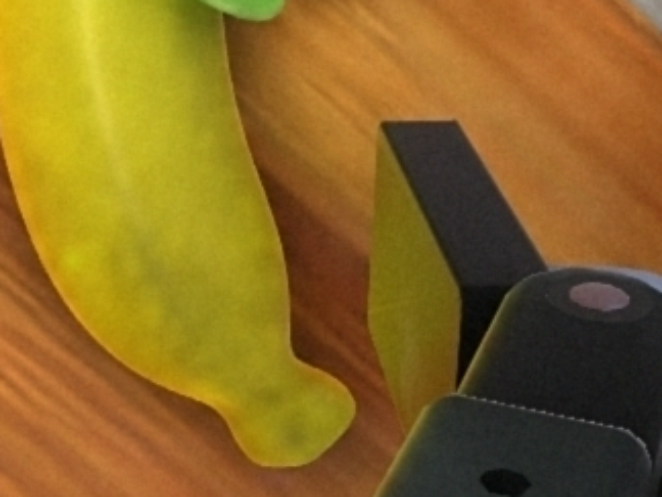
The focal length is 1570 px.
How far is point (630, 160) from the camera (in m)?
0.221
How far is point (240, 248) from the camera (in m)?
0.185
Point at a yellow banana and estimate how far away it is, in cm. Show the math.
Location: (119, 197)
Edge pixels: (22, 216), (244, 140)
Span in the image = √((244 - 22)² + (216 - 140)²) = 235 px
Actual span ≈ 2.9 cm
Depth = focal length · actual span / span in the image = 1570 · 2.9 / 235 = 19.4 cm
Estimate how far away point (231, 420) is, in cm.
20.0
